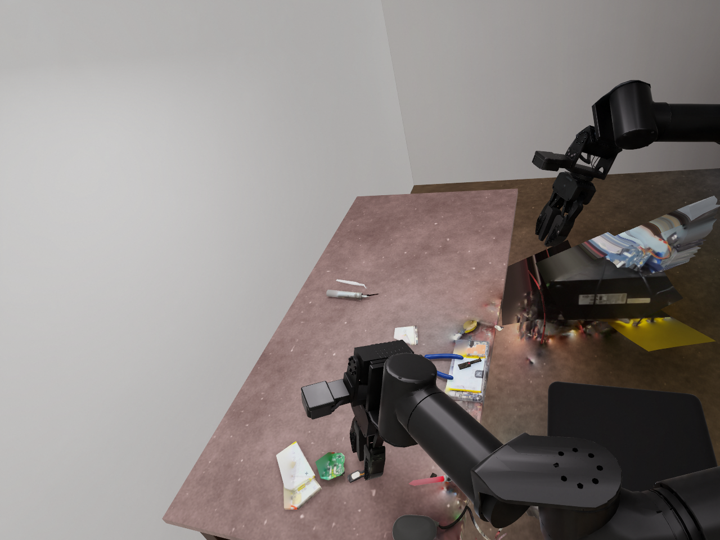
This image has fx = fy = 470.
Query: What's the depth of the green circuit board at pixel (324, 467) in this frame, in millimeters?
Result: About 913 mm from the camera.
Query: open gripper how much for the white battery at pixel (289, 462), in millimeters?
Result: Looks like 55 mm.
